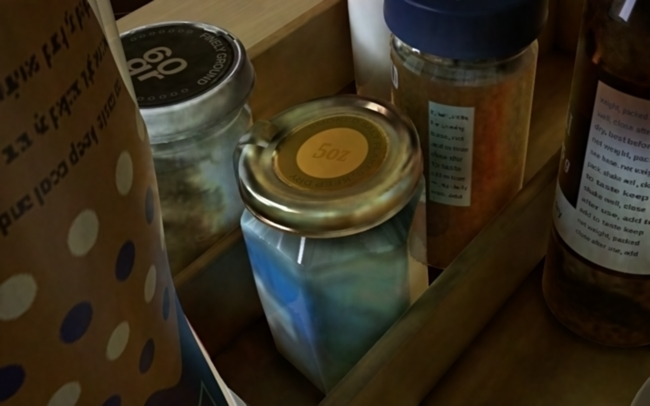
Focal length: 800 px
### Camera-to-point at x=577, y=392 range?
244 mm

### The point at x=179, y=380: more than 79 mm from the lens or not? Return a boolean.
true

### How far is the point at x=135, y=251 from where the picture was taken?
102 mm

### Which one is more in the foreground, the point at x=83, y=153 or the point at x=158, y=51?
the point at x=83, y=153

### Along the viewing direction, how far away is the point at x=157, y=77?
236 mm

### Tell me how far into the scene the point at x=496, y=73 sits, measured from the camera.
227 mm

